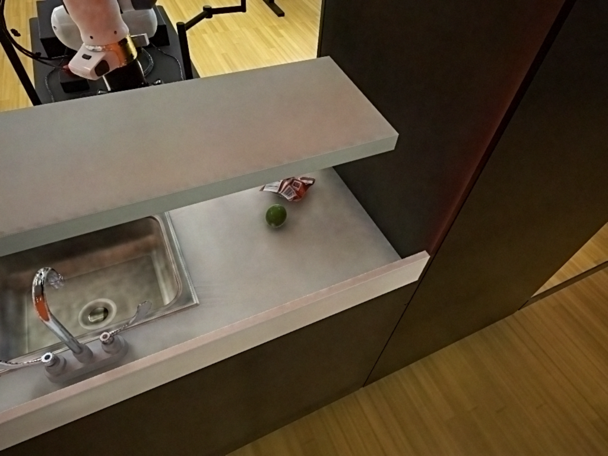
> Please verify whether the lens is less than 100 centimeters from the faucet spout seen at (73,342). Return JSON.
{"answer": true}
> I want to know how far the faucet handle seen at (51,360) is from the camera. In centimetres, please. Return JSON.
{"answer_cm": 72.4}
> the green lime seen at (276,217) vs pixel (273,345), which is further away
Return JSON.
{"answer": "green lime seen at (276,217)"}
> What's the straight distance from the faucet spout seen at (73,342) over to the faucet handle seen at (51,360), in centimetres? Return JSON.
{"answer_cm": 6.3}
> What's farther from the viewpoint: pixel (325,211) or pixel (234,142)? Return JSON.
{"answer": "pixel (325,211)"}
